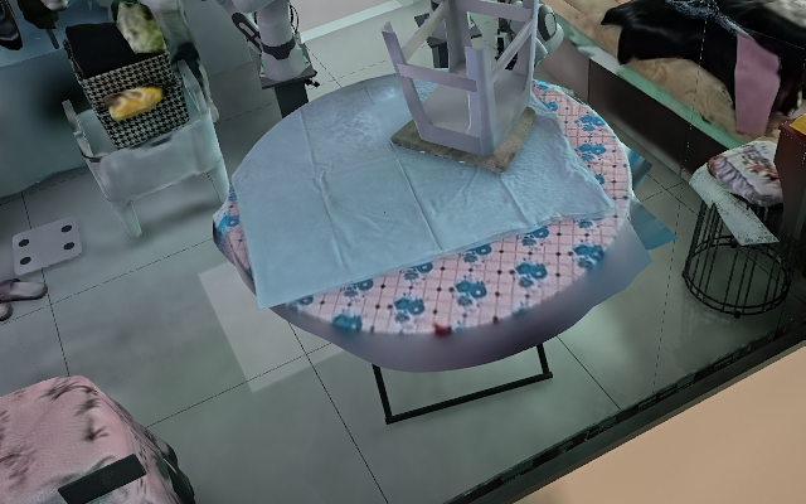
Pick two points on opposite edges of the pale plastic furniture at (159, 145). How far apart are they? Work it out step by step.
Actual span ≈ 51.5 cm
Edges: (92, 173), (214, 124)
Apparent span = √((214 − 92)² + (173 − 124)²) = 131 px
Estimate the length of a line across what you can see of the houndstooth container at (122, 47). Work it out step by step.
Actual span ≈ 36.4 cm
Edges: (74, 72), (162, 34)
Apparent span = √((162 − 74)² + (72 − 34)²) = 96 px
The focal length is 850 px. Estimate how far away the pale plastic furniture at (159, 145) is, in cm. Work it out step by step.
Distance = focal length × actual span ÷ apparent span = 850 × 51.5 ÷ 131 = 334.2 cm
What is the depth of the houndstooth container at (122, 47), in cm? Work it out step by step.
Distance = focal length × actual span ÷ apparent span = 850 × 36.4 ÷ 96 = 322.3 cm
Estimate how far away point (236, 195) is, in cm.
258.1
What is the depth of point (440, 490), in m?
2.609
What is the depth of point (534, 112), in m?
2.659
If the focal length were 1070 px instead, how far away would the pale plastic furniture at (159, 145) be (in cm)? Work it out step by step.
Distance = focal length × actual span ÷ apparent span = 1070 × 51.5 ÷ 131 = 420.6 cm
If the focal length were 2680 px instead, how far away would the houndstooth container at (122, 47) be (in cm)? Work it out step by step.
Distance = focal length × actual span ÷ apparent span = 2680 × 36.4 ÷ 96 = 1016.2 cm
